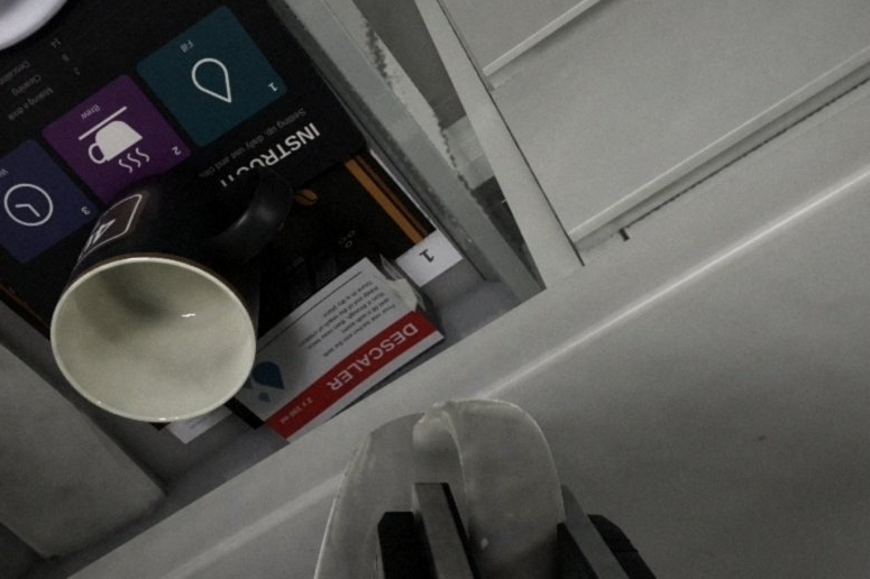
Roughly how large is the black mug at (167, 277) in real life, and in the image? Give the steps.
Real size ~ 12.2 cm
Edges: (134, 419), (191, 174)
Apparent size = sqrt((191 - 134)**2 + (419 - 174)**2) = 252 px
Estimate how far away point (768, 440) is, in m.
0.311
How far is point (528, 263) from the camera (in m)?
0.442
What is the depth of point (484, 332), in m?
0.319
